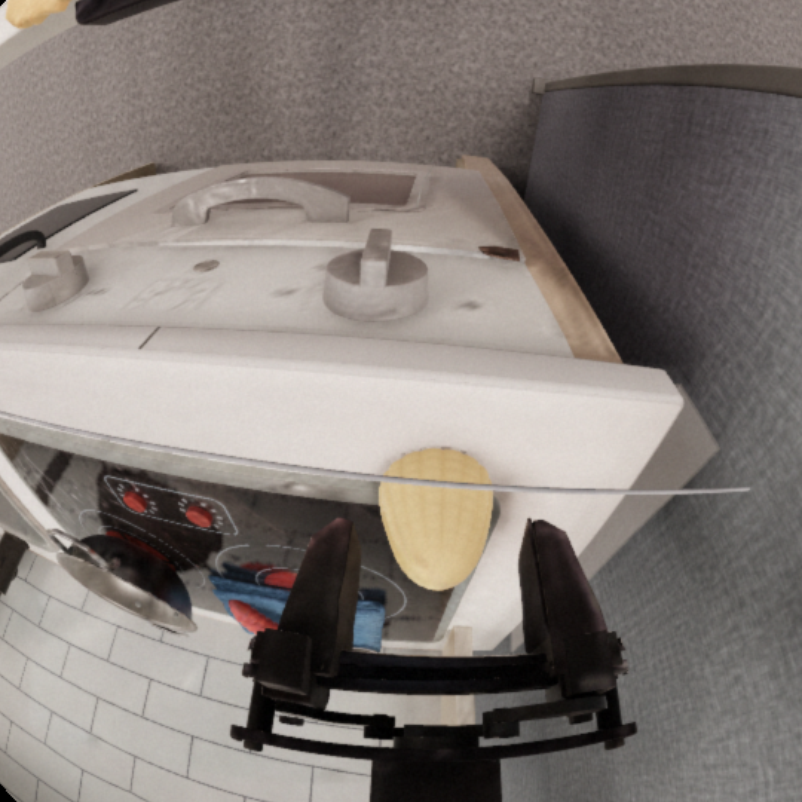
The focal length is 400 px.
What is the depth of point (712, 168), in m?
0.176
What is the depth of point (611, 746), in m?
0.066
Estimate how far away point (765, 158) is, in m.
0.131
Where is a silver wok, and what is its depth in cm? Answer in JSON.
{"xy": [132, 565], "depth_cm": 15.3}
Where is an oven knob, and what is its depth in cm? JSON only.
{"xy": [403, 293], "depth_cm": 13.7}
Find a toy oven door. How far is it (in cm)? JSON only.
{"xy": [468, 223], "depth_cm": 23.9}
